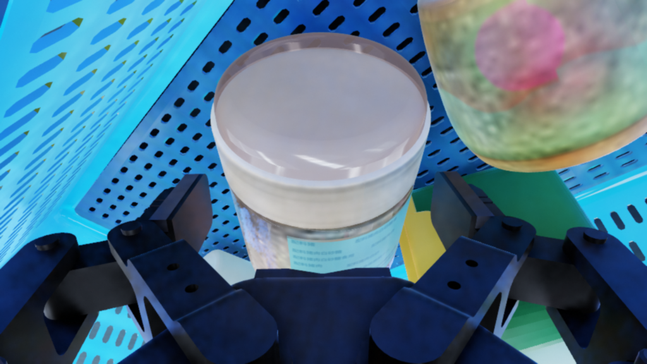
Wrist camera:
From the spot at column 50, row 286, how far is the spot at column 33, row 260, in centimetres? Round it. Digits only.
1
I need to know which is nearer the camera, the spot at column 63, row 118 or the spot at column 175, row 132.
spot at column 63, row 118
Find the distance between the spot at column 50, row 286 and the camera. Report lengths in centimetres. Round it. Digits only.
9
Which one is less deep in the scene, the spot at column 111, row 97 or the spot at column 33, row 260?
spot at column 33, row 260
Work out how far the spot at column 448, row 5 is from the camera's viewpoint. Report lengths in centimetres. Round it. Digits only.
9
